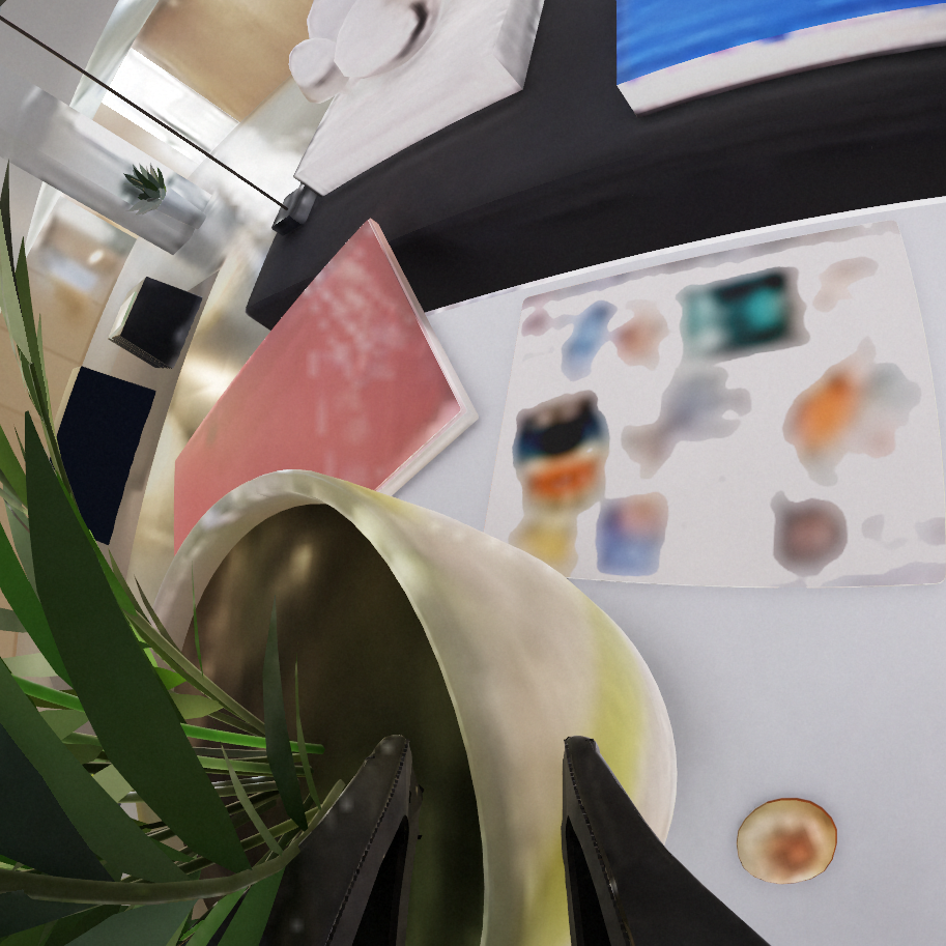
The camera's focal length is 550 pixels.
fingertips to the colourful sheet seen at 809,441: 17 centimeters.
TCP delta to the oval disc seen at 807,834: Right by 11 centimeters; down by 10 centimeters; forward by 2 centimeters.
